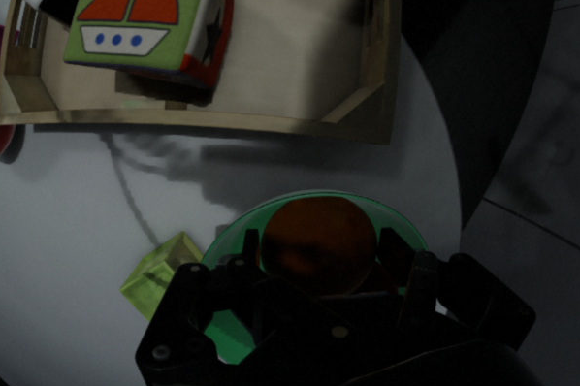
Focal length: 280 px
- tool-frame move to the point at (28,308): left 370 millimeters; down 156 millimeters; forward 53 millimeters
- the point at (412,186) left-right offset relative to the gripper: right 95 millimeters
- wrist-cam gripper alignment to the point at (112,140): left 163 millimeters; up 60 millimeters
